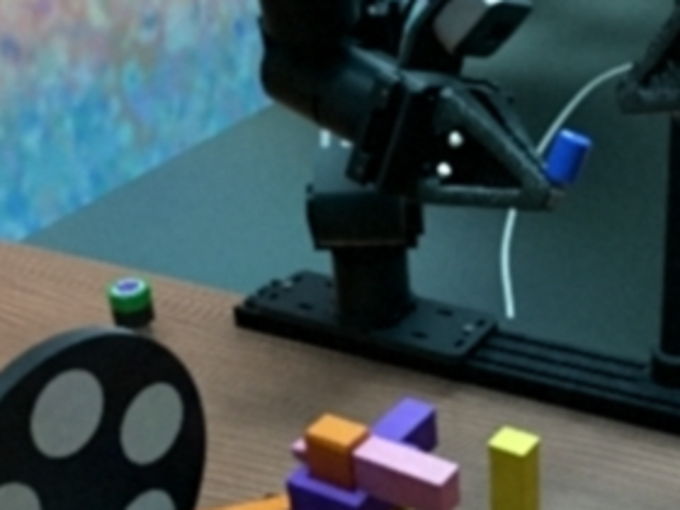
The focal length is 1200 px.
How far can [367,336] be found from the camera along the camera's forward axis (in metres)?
0.955

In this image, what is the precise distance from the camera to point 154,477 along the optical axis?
39.5cm

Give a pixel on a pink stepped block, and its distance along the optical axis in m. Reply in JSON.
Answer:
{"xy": [421, 486], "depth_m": 0.400}

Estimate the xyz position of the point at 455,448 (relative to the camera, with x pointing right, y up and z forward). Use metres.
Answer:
(0.083, -0.138, 0.857)

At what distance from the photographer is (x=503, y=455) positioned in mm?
352

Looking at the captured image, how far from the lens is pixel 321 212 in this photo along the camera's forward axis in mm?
898

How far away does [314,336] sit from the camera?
0.997 meters

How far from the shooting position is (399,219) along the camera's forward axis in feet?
2.926

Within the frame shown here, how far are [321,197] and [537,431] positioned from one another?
0.234 meters

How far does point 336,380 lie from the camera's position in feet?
3.136

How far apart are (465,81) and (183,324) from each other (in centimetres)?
45.2

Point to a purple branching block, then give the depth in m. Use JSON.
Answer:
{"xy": [358, 506], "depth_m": 0.415}

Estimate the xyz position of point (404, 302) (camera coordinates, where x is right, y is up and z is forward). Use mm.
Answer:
(52, -38, 963)

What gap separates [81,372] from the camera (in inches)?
14.20
